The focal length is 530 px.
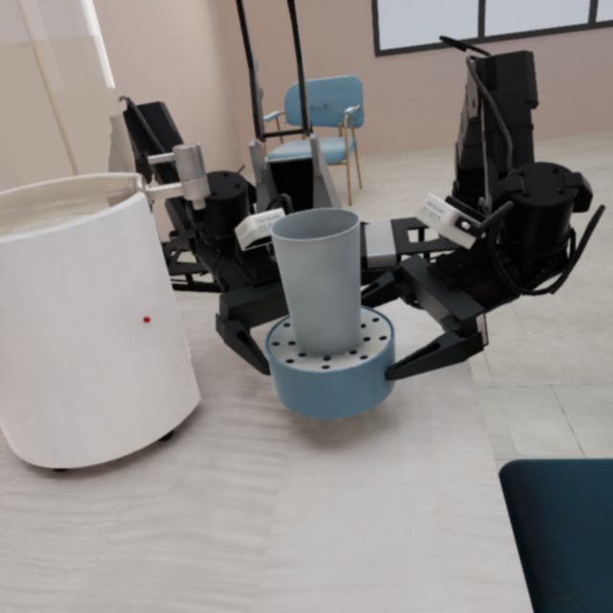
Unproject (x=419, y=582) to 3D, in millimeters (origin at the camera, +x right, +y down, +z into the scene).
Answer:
(77, 190, 364)

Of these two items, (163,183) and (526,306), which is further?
(526,306)

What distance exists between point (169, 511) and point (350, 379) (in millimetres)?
190

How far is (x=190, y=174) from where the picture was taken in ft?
1.553

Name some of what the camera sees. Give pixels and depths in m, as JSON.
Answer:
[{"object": "blue grey round drip tray", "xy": [309, 385], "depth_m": 0.440}, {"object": "silver perforated disc", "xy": [385, 329], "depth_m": 0.479}, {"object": "grey cup", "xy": [320, 248], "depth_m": 0.403}]

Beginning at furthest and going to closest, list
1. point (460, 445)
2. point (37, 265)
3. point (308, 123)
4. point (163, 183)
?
point (308, 123)
point (163, 183)
point (460, 445)
point (37, 265)

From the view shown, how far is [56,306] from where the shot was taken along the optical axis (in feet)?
1.358

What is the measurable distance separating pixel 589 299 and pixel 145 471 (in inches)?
80.44

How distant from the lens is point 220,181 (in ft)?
1.852

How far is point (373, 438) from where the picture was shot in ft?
1.624

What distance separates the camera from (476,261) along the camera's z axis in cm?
47.7

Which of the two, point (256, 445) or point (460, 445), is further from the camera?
point (256, 445)

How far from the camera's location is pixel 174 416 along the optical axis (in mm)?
515

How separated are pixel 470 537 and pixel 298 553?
128mm

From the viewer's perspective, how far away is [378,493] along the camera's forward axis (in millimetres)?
436

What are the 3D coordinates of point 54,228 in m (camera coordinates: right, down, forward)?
(-0.190, -0.059, 0.398)

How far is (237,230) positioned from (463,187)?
0.565 m

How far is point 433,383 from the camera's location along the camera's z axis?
1.824 ft
